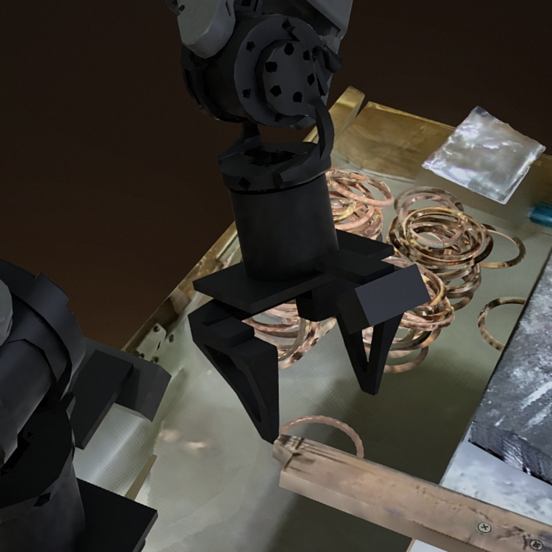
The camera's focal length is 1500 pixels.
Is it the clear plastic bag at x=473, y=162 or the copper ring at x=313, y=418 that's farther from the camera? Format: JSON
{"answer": "clear plastic bag"}

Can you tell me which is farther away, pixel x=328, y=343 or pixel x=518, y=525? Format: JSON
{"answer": "pixel x=328, y=343"}

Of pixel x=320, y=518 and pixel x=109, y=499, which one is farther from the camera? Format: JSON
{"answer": "pixel x=320, y=518"}

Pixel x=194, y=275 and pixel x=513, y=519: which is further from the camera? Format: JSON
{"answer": "pixel x=194, y=275"}

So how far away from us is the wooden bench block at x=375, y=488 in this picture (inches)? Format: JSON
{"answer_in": 30.5}

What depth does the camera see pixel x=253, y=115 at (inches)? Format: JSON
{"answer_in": 32.2}

